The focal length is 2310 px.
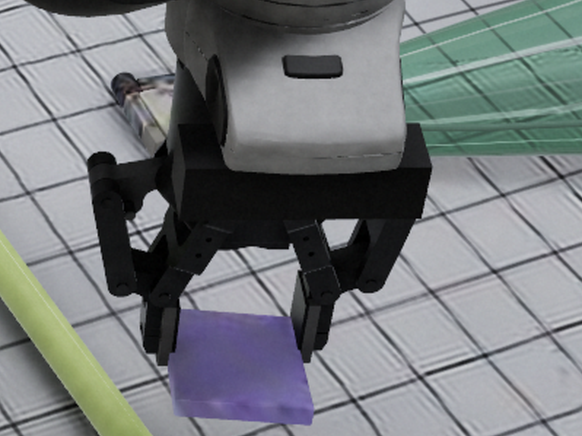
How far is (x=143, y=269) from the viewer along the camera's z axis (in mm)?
949

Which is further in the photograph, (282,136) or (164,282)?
(164,282)

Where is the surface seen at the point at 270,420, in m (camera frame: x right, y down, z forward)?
(-0.009, 0.085, 0.965)

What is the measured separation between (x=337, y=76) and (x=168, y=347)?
0.198 metres

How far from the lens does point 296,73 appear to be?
32.13 inches

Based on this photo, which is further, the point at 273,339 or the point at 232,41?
the point at 273,339

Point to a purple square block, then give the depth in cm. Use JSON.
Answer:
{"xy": [212, 382], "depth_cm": 96.5}

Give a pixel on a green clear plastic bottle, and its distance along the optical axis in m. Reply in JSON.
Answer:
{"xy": [537, 69], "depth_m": 1.197}

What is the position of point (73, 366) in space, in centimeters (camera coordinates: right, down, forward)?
(-10.0, 6.9, 106.3)

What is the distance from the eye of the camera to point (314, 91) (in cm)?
81.5

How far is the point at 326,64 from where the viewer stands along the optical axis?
0.820 meters

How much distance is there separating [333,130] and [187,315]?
207 mm

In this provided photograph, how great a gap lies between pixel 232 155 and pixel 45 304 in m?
0.303

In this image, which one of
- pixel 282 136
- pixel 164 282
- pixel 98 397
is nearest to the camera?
pixel 282 136

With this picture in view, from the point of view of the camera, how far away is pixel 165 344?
97.2 cm

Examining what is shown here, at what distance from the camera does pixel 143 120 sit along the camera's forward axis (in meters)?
1.208

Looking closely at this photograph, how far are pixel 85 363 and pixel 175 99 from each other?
21.1cm

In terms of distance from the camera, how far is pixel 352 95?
0.817 m

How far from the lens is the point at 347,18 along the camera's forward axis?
0.830m
